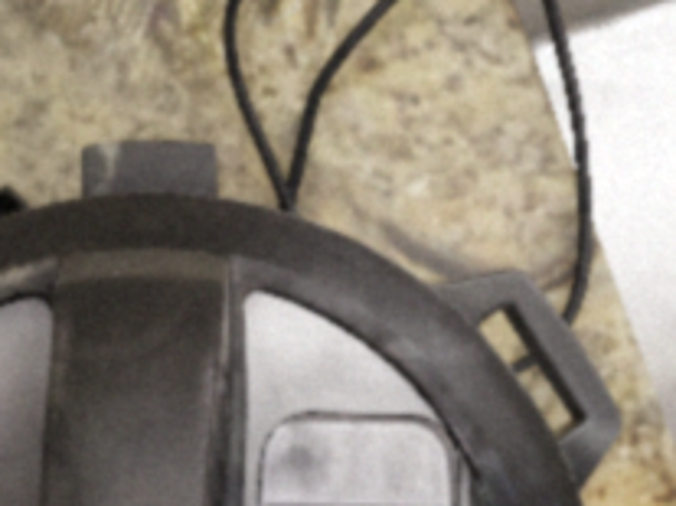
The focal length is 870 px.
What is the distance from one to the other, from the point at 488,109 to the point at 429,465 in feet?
0.992

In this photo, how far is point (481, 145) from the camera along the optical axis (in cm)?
46.9

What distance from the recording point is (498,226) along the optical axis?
46.2 cm

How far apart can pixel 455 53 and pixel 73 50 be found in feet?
0.662

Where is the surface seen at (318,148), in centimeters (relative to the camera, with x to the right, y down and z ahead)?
(-1.3, -5.3, 46.3)

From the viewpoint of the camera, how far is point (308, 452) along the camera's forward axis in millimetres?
197

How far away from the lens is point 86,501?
144 millimetres

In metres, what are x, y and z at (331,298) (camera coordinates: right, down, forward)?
(-0.002, 0.012, 0.208)

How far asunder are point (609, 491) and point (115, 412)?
34.8 centimetres

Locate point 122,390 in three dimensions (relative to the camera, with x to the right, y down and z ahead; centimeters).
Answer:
(-4.1, 2.6, 15.8)

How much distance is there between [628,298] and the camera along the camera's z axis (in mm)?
616

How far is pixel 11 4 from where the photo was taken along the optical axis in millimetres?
466

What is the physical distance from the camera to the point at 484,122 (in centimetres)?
47.2

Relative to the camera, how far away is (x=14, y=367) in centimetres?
19.5

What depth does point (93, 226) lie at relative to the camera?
207mm
